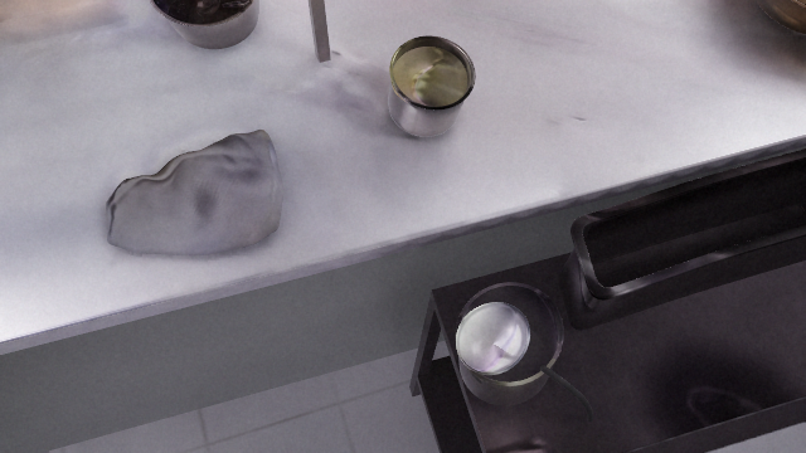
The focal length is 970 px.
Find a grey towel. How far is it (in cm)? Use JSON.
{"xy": [229, 178], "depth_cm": 140.7}
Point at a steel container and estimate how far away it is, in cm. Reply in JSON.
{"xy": [422, 126], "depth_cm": 147.0}
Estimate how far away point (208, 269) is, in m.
1.405
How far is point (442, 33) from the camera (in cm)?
159.4
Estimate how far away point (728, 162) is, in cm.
155.3
